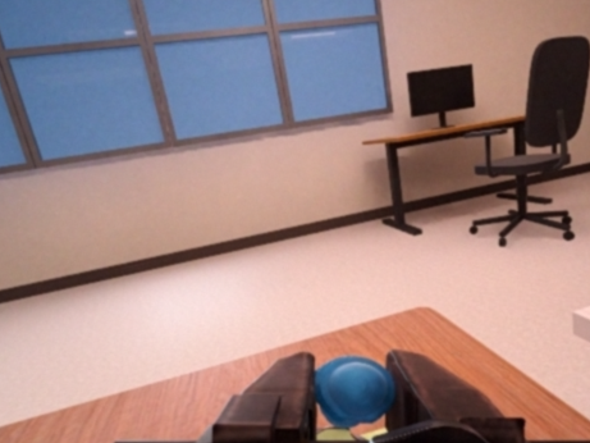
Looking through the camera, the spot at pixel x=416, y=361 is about 10.2 cm away.
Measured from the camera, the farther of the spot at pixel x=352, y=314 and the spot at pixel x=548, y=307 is the spot at pixel x=352, y=314.
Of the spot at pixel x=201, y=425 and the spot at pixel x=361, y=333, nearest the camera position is the spot at pixel x=201, y=425.
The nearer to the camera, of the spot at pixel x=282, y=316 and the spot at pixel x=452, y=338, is the spot at pixel x=452, y=338.
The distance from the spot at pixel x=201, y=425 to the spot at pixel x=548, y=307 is 166.2 cm.
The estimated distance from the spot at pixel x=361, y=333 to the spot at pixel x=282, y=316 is 162.3 cm.
